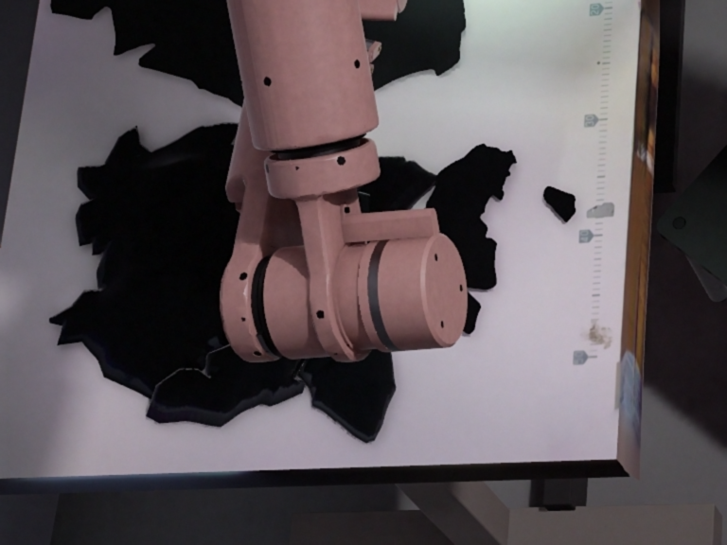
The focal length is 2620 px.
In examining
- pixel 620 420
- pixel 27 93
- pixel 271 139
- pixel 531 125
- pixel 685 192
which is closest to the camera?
pixel 271 139

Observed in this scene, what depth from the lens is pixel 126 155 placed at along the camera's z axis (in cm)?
217.1

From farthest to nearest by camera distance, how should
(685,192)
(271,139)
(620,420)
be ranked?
(685,192) → (620,420) → (271,139)

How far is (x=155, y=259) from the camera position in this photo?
6.861 feet

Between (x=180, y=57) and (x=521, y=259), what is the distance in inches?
14.59

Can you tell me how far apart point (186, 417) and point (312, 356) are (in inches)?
21.88

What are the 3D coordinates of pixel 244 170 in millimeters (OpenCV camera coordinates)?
(-70, -60, 1553)

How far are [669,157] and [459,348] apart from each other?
2.719 feet

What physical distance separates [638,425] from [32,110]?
61.8 centimetres

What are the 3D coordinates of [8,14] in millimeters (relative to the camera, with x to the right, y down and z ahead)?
(-387, -282, 2858)

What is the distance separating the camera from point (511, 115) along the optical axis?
2071 millimetres

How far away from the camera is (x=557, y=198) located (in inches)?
79.59

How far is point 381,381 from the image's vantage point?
2.01 meters

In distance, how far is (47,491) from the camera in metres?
2.11

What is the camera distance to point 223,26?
2.19 metres

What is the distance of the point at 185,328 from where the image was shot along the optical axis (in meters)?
2.07

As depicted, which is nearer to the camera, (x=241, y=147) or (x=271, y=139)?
(x=271, y=139)

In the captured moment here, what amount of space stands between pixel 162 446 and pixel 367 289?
0.62 metres

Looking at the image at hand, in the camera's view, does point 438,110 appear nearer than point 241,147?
No

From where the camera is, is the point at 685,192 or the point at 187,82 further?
the point at 685,192

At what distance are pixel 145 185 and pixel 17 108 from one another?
30.44 inches

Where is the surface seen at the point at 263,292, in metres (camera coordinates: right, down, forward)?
(-0.057, 0.012, 1.500)

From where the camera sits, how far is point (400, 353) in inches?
79.51
